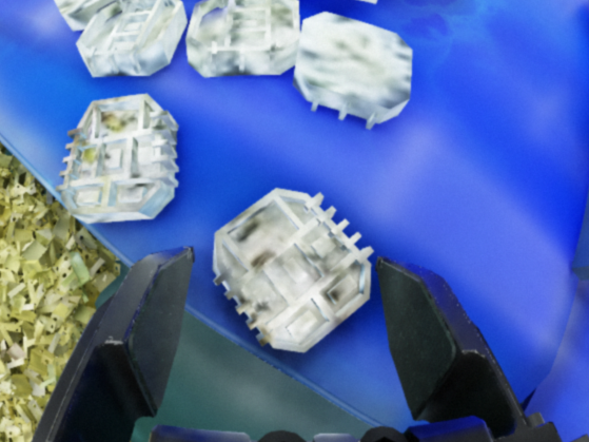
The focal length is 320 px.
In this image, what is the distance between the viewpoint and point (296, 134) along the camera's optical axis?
12.2 cm

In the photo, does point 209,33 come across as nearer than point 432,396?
No

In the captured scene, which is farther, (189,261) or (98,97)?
(98,97)

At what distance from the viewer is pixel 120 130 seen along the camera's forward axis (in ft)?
0.349

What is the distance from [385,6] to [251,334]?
0.569 feet

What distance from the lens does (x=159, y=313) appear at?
0.068 metres

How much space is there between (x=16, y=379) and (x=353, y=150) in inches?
7.06

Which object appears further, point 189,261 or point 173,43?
point 173,43

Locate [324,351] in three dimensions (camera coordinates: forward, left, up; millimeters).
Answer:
(107, -11, -46)

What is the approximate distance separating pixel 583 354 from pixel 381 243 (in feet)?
0.472

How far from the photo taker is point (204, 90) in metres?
0.123

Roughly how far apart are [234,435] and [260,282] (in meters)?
0.074

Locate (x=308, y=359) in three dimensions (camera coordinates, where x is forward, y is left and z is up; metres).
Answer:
(0.106, -0.005, -0.049)

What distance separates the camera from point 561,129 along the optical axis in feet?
0.465

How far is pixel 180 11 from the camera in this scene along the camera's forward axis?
116 mm

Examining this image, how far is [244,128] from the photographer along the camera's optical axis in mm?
121

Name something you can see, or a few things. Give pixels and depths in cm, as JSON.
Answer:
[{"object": "whitish octagonal block", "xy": [162, 17], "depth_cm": 12.0}]

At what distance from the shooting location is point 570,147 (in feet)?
0.460
